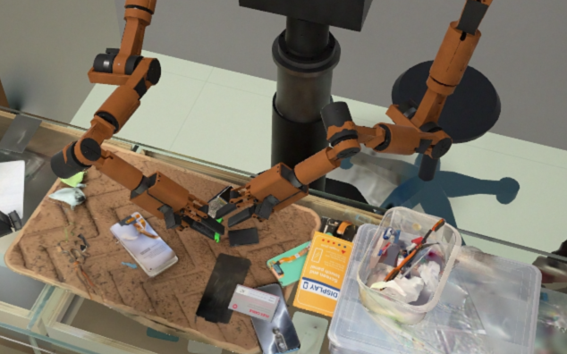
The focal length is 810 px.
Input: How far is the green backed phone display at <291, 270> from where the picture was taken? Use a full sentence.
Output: Judging by eye, the green backed phone display at <291, 270> is 1.76 m from the camera.
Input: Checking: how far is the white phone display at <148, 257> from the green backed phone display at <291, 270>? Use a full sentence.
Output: A straight line from the white phone display at <148, 257> to the green backed phone display at <291, 270> would be 0.32 m long.
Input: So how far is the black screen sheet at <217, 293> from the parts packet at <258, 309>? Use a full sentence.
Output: The 3D distance between the black screen sheet at <217, 293> and the parts packet at <258, 309> comes to 0.10 m.
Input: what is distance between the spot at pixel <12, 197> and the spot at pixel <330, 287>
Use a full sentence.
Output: Between the spot at pixel <12, 197> and the spot at pixel <330, 287>, the distance is 0.77 m.
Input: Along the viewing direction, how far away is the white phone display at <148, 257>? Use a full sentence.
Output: The white phone display at <148, 257> appears at a camera distance of 1.76 m.
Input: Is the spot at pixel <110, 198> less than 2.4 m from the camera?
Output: yes
